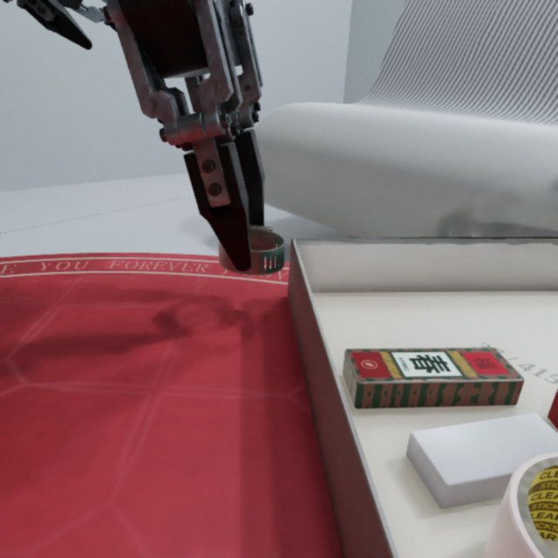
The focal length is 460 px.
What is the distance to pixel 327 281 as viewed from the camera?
26.9 cm

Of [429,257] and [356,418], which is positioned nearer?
[356,418]

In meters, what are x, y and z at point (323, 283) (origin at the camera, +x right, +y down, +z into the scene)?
(0.026, 0.003, 0.269)

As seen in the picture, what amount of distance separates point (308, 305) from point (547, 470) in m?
0.101

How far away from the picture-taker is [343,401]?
0.132 meters

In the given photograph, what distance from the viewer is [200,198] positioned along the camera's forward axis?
0.201m

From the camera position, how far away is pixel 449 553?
0.127 metres

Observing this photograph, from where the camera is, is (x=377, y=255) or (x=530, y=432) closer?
(x=530, y=432)

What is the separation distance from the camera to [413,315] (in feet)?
0.823

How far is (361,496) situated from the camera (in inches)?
4.34

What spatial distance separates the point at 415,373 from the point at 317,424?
0.044m

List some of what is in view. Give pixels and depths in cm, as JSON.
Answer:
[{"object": "small patterned box", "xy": [431, 382], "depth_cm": 17.6}, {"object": "hose clamp", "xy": [260, 248], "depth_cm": 25.5}]

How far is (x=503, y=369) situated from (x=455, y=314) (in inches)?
2.78

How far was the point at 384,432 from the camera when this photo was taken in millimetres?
169

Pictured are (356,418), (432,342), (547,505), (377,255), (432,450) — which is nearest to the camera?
(547,505)

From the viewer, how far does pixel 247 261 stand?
22.1 centimetres

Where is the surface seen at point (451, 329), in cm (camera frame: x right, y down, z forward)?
(8.9, 2.6, 23.9)

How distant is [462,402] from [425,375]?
1.9 centimetres
